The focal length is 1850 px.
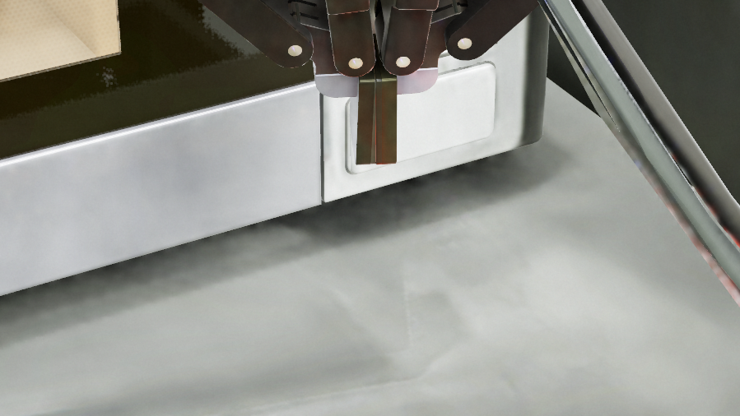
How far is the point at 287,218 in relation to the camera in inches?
31.80

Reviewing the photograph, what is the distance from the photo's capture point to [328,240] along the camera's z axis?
0.792 metres

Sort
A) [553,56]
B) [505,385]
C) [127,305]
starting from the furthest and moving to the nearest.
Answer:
1. [553,56]
2. [127,305]
3. [505,385]

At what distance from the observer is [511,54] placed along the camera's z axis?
78.7 cm

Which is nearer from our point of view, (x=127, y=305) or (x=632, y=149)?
(x=632, y=149)

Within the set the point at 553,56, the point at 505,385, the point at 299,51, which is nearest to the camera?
the point at 299,51

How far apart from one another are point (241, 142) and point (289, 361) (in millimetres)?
90

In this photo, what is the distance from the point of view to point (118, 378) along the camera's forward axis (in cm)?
70.5

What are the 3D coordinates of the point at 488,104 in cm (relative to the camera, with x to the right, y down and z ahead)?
(5.1, -4.4, 78.9)

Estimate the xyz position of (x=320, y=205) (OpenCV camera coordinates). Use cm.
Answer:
(-2.2, -0.1, 81.7)

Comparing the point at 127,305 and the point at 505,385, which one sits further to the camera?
the point at 127,305

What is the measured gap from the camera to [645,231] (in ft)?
2.622

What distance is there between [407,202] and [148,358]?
158 millimetres

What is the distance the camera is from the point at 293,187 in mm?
758

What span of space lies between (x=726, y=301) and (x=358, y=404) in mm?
165

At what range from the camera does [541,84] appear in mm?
804

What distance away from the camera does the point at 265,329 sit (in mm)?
734

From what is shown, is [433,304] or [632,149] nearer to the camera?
[632,149]

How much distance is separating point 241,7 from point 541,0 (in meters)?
0.251

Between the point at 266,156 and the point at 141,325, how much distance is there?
84 millimetres

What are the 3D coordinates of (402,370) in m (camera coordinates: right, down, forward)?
(0.013, 0.062, 0.710)

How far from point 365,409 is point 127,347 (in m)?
0.101

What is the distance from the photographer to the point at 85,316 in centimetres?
74.1
